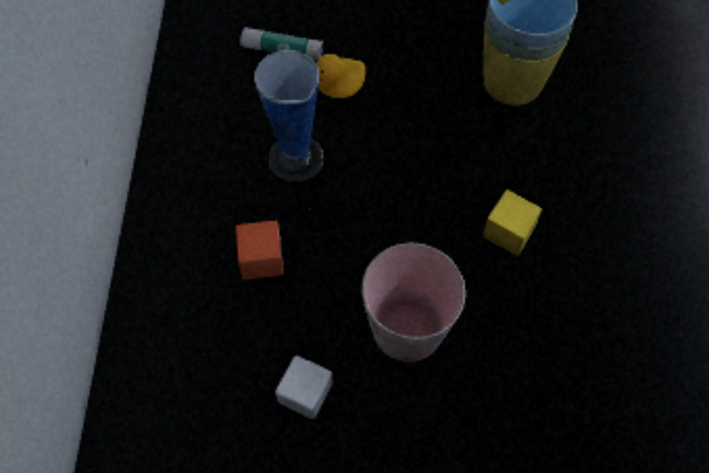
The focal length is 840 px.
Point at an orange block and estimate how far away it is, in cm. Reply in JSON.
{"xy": [267, 253], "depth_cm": 68.5}
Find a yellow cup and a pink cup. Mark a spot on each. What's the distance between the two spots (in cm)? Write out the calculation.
Yellow cup: at (503, 78), depth ~ 76.8 cm
Pink cup: at (426, 294), depth ~ 68.4 cm
Difference in the image plane ~ 20.0 cm
Depth difference = 76.8 - 68.4 = 8.4 cm
Straight-line distance = sqrt(difference in the image plane**2 + depth difference**2) = sqrt(20.0**2 + 8.4**2) = 21.7 cm
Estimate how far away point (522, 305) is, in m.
0.699
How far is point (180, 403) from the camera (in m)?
0.654
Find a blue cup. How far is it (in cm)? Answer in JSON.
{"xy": [292, 82], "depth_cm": 71.5}
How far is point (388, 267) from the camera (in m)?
0.653
